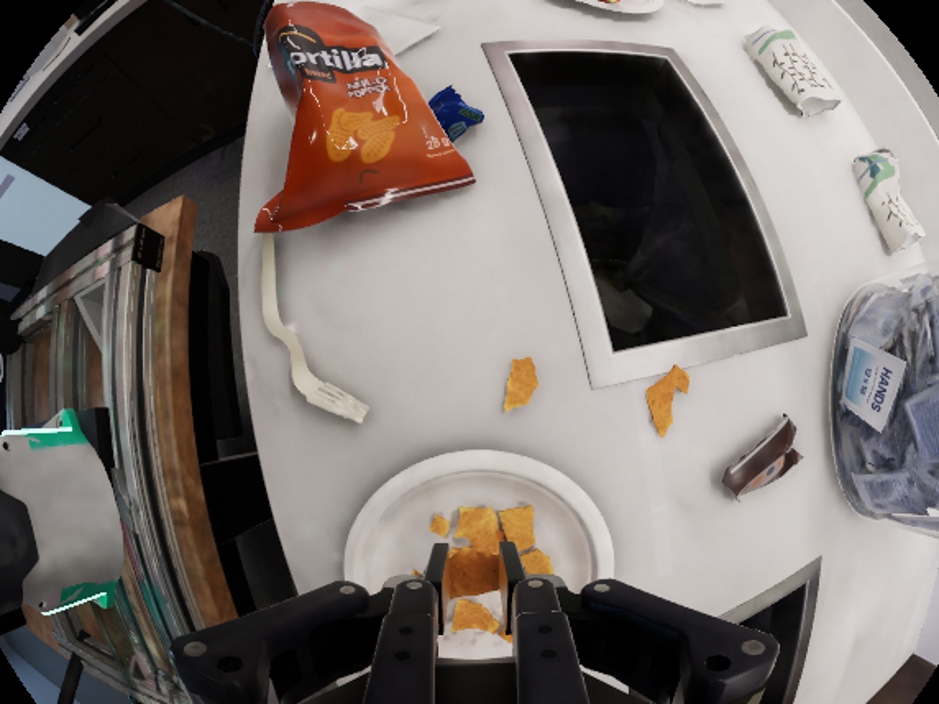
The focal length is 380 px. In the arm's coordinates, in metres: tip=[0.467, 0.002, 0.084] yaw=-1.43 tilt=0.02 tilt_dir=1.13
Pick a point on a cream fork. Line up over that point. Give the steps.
Cream fork: at (270, 309)
Going straight down, the gripper lands at: (476, 524)
Offset right in the picture ≈ -0.124 m
Offset up in the picture ≈ 0.121 m
Picture right, in the arm's axes = (cos(yaw), sin(yaw)) = (cos(-1.43), sin(-1.43)) = (0.140, -0.990)
Picture up, in the arm's axes = (-sin(yaw), cos(yaw)) = (0.990, 0.140)
Move = offset right · picture right + offset up · picture up = -0.124 · (0.140, -0.990) + 0.121 · (0.990, 0.140) = (0.102, 0.140) m
New position = tip + move = (0.467, 0.002) + (0.102, 0.140) = (0.569, 0.142) m
Length of the move = √(0.102² + 0.140²) = 0.173 m
Lined up before moving (within 0.02 m)? 0.173 ≥ 0.02, so no
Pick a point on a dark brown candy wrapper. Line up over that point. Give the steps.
Dark brown candy wrapper: at (754, 466)
Going straight down, the gripper lands at: (476, 524)
Offset right in the picture ≈ 0.172 m
Offset up in the picture ≈ 0.024 m
Picture right, in the arm's axes = (cos(yaw), sin(yaw)) = (cos(-1.43), sin(-1.43)) = (0.140, -0.990)
Picture up, in the arm's axes = (-sin(yaw), cos(yaw)) = (0.990, 0.140)
Move = offset right · picture right + offset up · picture up = 0.172 · (0.140, -0.990) + 0.024 · (0.990, 0.140) = (0.048, -0.167) m
New position = tip + move = (0.467, 0.002) + (0.048, -0.167) = (0.515, -0.165) m
Length of the move = √(0.048² + (-0.167)²) = 0.174 m
Lined up before moving (within 0.02 m)? 0.174 ≥ 0.02, so no
